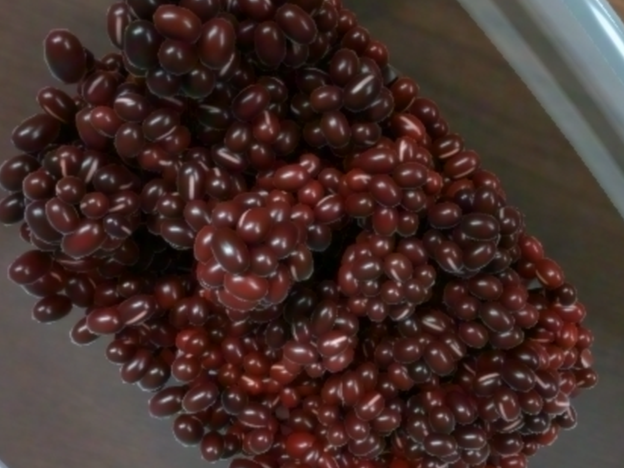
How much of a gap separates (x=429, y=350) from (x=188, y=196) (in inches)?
2.35

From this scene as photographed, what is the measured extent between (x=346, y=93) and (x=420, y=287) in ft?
0.14

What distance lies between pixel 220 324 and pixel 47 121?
5.5 cm

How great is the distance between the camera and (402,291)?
0.348ft

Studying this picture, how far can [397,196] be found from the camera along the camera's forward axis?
98 mm

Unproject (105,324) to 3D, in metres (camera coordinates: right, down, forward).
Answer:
(-0.041, 0.018, 0.106)

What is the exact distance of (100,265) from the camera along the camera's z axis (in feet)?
0.37

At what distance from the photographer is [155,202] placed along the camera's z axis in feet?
0.34

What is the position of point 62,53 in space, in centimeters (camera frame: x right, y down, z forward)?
(-4.0, -2.9, 8.8)

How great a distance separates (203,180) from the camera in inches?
4.01

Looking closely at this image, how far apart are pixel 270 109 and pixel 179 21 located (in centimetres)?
2.5

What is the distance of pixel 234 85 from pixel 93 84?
0.02 meters

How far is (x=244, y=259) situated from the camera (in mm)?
87

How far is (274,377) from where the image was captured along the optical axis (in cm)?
12.2

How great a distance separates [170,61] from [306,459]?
0.09 meters

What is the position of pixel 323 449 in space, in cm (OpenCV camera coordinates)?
(0.3, 5.1, 12.1)

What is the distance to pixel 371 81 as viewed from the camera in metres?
0.09

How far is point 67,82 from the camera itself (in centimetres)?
9.4
